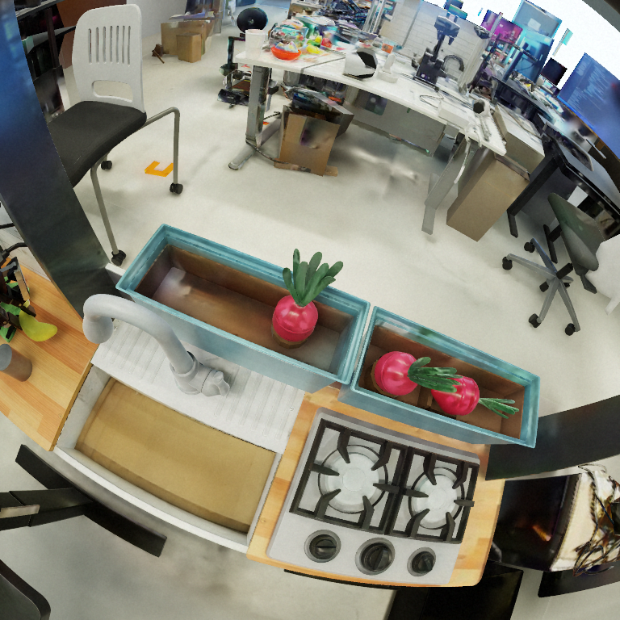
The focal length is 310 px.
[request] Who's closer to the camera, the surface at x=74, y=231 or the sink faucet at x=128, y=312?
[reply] The sink faucet at x=128, y=312.
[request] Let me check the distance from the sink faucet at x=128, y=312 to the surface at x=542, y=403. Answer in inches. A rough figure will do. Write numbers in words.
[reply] Sixty-five inches.
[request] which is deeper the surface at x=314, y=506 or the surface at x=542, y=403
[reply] The surface at x=542, y=403.
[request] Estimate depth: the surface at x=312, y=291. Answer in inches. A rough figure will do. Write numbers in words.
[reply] Twelve inches.
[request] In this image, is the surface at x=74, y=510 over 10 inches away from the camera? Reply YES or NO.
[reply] YES.
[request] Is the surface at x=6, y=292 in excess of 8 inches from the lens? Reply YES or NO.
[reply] YES.
